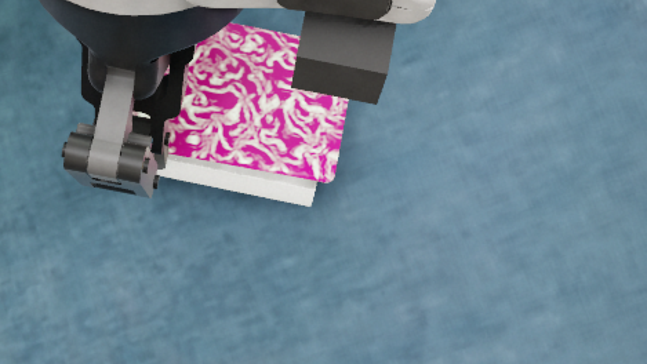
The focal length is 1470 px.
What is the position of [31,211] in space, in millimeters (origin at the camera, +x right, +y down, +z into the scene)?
(-116, 12, 582)

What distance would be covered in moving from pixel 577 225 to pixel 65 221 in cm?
20.6

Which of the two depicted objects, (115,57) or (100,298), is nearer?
(115,57)

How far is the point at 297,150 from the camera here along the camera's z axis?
56.1cm

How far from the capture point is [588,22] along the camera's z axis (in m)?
0.622

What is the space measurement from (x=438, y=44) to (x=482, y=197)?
0.224 feet

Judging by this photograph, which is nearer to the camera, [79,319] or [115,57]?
[115,57]

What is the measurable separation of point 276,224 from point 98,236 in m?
0.071

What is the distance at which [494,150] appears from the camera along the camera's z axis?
0.603 meters

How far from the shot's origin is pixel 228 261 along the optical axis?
582mm

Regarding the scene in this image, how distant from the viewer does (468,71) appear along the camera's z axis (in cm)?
61.2

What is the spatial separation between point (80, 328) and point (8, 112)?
94 millimetres

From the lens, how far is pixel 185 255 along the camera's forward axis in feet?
1.908

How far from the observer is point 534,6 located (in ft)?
2.043

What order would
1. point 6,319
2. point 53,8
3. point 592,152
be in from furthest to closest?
1. point 592,152
2. point 6,319
3. point 53,8

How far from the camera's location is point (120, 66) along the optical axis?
0.449m

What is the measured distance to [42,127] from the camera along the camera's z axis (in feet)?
1.942

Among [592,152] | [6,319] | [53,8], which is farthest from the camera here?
[592,152]

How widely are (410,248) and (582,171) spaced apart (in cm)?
7.9

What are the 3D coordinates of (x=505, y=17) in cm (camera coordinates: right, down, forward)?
(7.7, -7.0, 62.0)

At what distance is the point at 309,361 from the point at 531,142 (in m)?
0.130

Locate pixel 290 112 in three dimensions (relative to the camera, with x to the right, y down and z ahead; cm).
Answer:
(-1.3, -2.7, 56.6)

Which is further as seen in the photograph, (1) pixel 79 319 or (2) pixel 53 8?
(1) pixel 79 319
